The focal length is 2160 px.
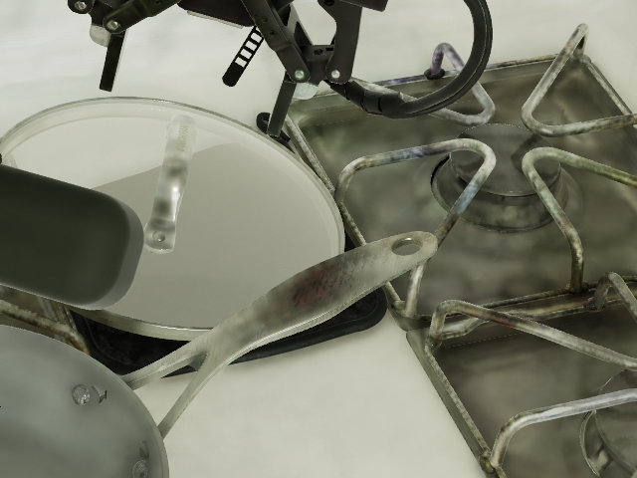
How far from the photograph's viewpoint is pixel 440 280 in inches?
50.00

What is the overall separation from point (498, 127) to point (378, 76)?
97 mm

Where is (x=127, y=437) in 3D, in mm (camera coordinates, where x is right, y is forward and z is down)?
(-91, 1035, 95)

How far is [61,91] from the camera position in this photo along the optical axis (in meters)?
1.351

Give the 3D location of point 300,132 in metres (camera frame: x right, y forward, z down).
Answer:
(-0.011, 1.337, -0.066)

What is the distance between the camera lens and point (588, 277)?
128.4 centimetres

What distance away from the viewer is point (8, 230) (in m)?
0.547

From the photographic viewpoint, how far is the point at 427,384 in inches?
46.33

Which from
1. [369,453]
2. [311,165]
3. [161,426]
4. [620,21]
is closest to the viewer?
[161,426]

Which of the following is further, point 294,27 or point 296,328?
point 294,27

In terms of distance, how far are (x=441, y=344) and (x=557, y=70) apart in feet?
0.749

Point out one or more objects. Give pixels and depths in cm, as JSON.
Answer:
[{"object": "stove grate", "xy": [489, 466], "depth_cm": 112.5}]

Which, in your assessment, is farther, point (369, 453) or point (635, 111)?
point (635, 111)

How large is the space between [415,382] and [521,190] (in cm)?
17.4

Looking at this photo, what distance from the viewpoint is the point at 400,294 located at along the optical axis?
1.258 metres

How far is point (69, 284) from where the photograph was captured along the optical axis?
0.544 m

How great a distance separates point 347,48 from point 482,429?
0.733ft

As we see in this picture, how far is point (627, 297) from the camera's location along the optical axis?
1190 mm
